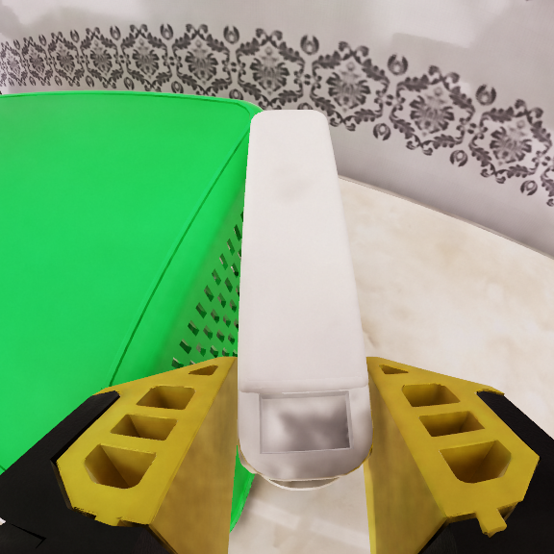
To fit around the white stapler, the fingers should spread 2.7 cm.
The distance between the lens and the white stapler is 6.6 cm.
